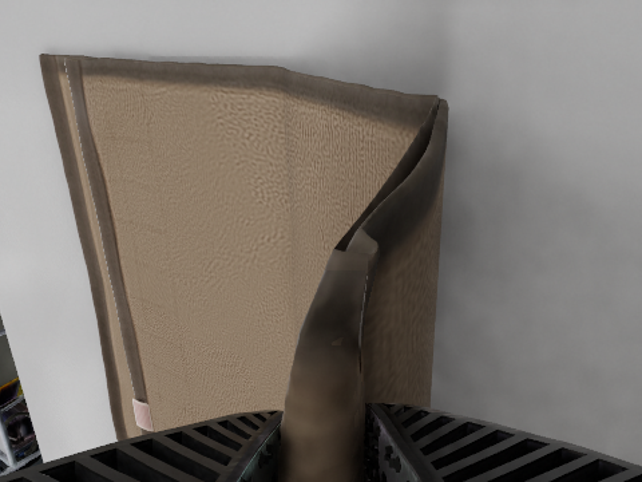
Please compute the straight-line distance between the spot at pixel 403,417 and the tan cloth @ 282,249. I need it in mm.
219 mm
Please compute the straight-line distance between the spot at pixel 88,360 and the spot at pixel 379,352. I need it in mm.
438 mm
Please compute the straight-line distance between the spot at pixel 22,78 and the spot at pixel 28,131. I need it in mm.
38 mm
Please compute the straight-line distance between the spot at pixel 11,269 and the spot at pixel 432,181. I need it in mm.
489 mm
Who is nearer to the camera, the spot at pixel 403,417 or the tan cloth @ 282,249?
the spot at pixel 403,417
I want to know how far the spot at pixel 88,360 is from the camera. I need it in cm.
47 cm
